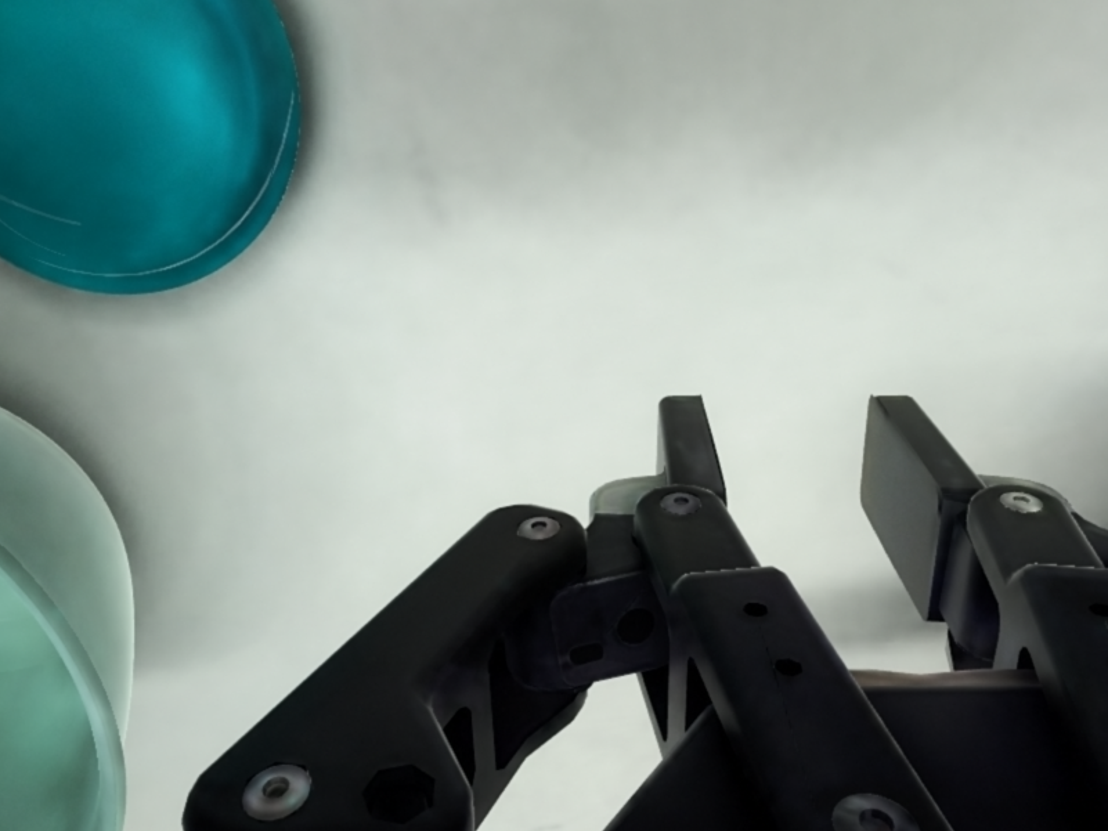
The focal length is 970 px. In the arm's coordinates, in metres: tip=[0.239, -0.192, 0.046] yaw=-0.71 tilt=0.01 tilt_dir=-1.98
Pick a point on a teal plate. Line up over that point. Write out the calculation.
Teal plate: pixel (17, 43)
Spot straight below the gripper: (715, 291)
Offset right in the picture ≈ -0.166 m
Offset up in the picture ≈ 0.064 m
Picture right, in the arm's axes = (cos(yaw), sin(yaw)) = (cos(-0.71), sin(-0.71)) = (0.758, -0.652)
Picture up, in the arm's axes = (-sin(yaw), cos(yaw)) = (0.652, 0.758)
Move = offset right * picture right + offset up * picture up = -0.166 * (0.758, -0.652) + 0.064 * (0.652, 0.758) = (-0.084, 0.157) m
New position = tip + move = (0.239, -0.192) + (-0.084, 0.157) = (0.155, -0.035) m
Distance to move = sqrt((-0.084)^2 + 0.157^2) = 0.178 m
Lined up to begin with (within 0.02 m)? 0.178 >= 0.02, so no
